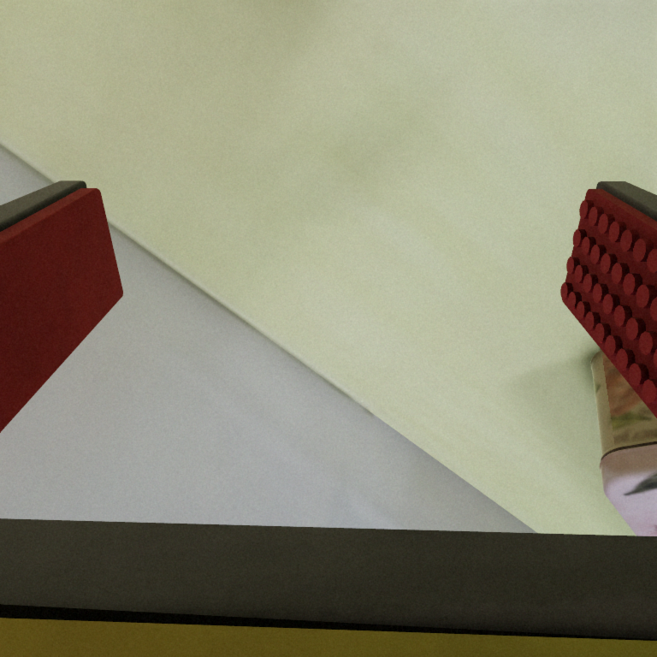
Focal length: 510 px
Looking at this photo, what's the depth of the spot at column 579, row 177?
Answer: 8.6 in
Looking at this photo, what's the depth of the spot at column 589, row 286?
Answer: 3.3 in
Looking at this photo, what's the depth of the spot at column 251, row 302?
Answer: 12.9 in
